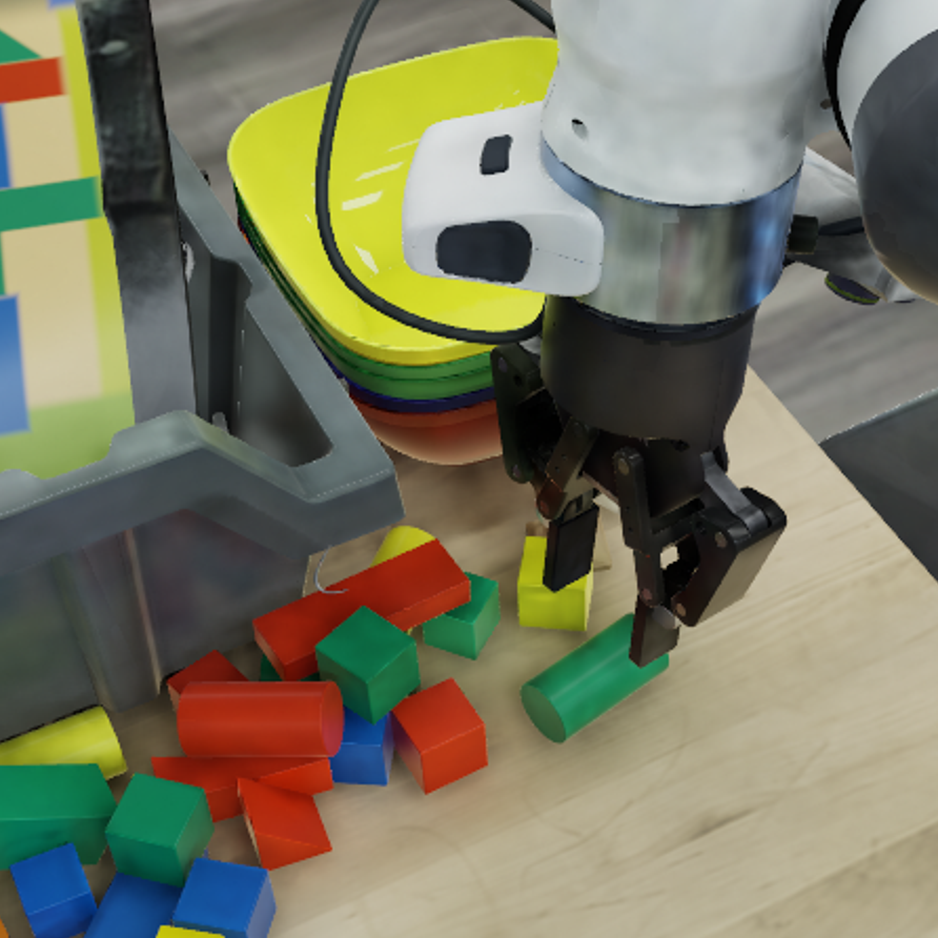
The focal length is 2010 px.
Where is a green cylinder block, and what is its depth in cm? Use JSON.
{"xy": [594, 674], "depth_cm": 84.5}
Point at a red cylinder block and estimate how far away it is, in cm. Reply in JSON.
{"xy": [310, 711], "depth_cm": 79.2}
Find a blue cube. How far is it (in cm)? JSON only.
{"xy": [236, 913], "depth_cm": 76.7}
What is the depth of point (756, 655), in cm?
89.0
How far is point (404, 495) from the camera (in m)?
0.95
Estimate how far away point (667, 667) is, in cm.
86.9
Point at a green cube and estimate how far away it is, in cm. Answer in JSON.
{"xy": [160, 848], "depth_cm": 77.1}
